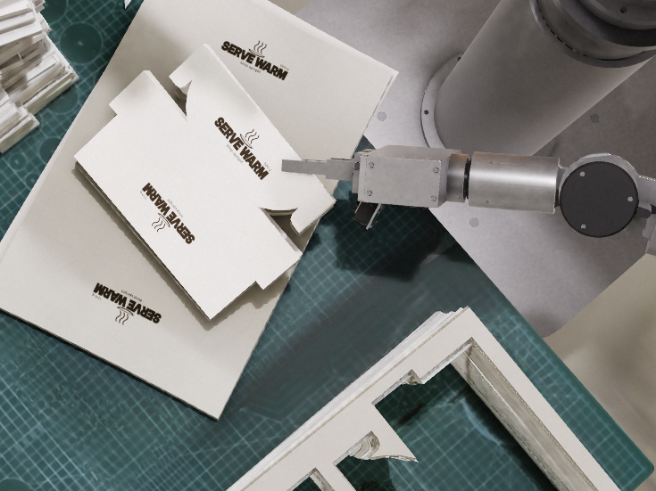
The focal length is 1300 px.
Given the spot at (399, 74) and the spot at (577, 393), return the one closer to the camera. the spot at (577, 393)
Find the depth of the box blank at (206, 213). ~1.29 metres
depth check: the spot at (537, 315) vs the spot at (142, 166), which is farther the spot at (537, 315)
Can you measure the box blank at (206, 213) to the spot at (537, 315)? ~0.66 metres
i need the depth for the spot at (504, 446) ~1.37 metres
